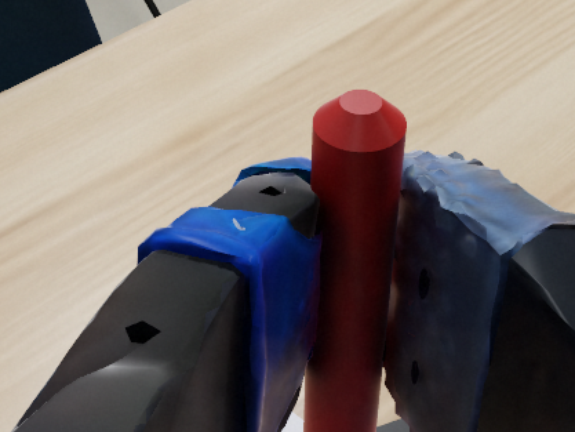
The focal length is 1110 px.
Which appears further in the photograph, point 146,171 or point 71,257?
point 146,171

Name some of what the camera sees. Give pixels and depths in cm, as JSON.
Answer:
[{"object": "red rod", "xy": [335, 371], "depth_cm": 11.0}]

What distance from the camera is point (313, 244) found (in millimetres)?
96

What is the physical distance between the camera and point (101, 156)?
45.5 centimetres

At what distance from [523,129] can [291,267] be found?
1.304ft

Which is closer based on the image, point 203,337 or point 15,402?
point 203,337

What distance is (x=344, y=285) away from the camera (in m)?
0.102

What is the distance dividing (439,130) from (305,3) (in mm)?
115

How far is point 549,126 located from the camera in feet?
1.569

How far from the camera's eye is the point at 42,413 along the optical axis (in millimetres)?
65

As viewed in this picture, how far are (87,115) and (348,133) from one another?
396mm

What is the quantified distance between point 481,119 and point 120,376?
42.3 centimetres

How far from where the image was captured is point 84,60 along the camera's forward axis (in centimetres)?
50.6

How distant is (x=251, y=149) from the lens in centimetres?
46.1

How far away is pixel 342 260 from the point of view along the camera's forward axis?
10.0 centimetres

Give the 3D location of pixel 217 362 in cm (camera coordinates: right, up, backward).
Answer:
(-0.5, -1.1, -8.6)

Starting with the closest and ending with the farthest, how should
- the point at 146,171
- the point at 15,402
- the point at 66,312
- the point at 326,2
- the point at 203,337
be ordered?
1. the point at 203,337
2. the point at 15,402
3. the point at 66,312
4. the point at 146,171
5. the point at 326,2

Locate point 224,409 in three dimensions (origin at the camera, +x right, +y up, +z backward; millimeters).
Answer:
(-5, -16, -92)
